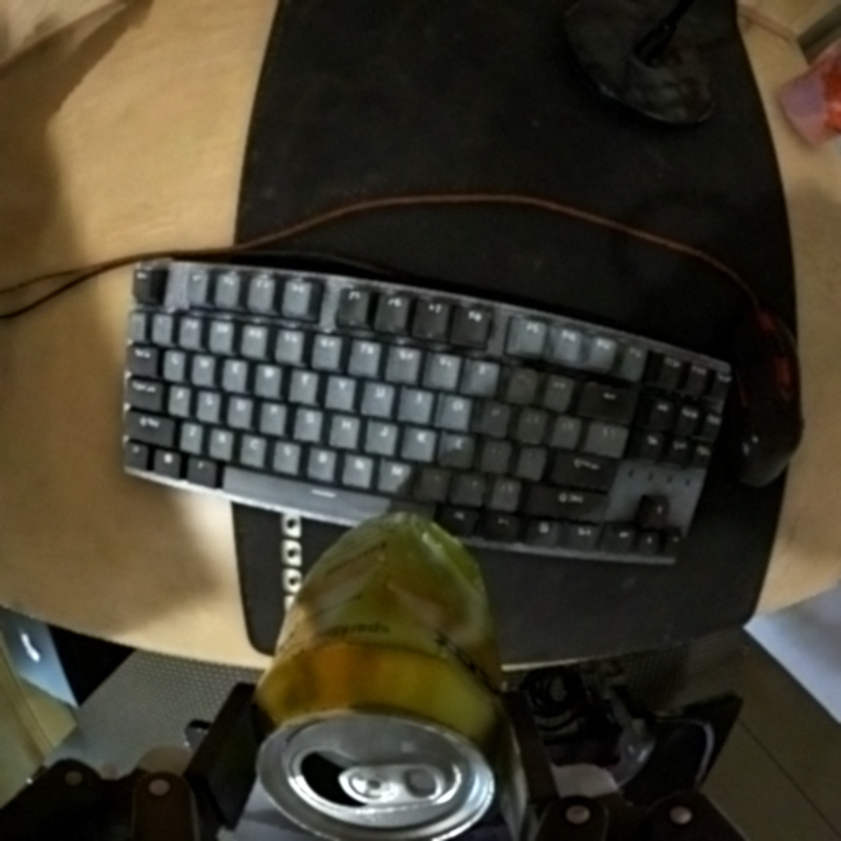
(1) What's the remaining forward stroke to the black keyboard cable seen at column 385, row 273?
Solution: About 13.7 cm
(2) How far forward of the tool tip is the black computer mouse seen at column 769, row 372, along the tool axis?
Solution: About 11.6 cm
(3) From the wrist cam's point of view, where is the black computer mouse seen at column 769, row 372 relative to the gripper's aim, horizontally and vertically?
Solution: 23.0 cm right, 10.0 cm up
